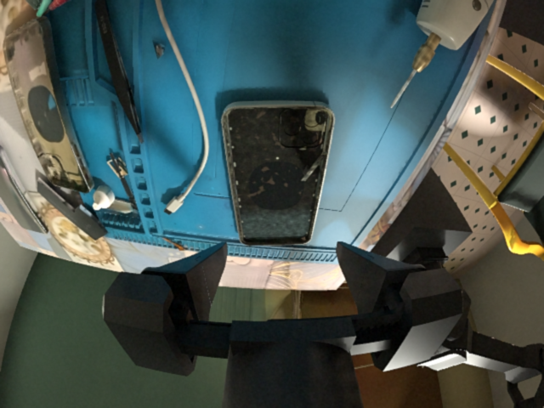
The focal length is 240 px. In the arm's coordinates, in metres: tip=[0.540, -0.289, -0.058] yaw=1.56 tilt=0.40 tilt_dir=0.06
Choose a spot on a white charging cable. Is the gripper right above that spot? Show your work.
White charging cable: pixel (168, 210)
Going straight down, the gripper lands at: (279, 210)
Error right in the image: about -0.099 m
Error up in the image: about 0.008 m
Image right, in the arm's axes = (cos(yaw), sin(yaw)) = (cos(1.56), sin(1.56)) = (0.011, 1.000)
Image up, in the arm's axes = (-sin(yaw), cos(yaw)) = (-1.000, 0.011)
Move = error right * image right + error up * image up = -0.099 * (0.011, 1.000) + 0.008 * (-1.000, 0.011) = (-0.009, -0.099) m
New position = tip + move = (0.540, -0.289) + (-0.009, -0.099) = (0.531, -0.388) m
Distance to move = sqrt((-0.009)^2 + (-0.099)^2) = 0.099 m
Lined up (within 0.02 m)? 0.099 >= 0.02, so no
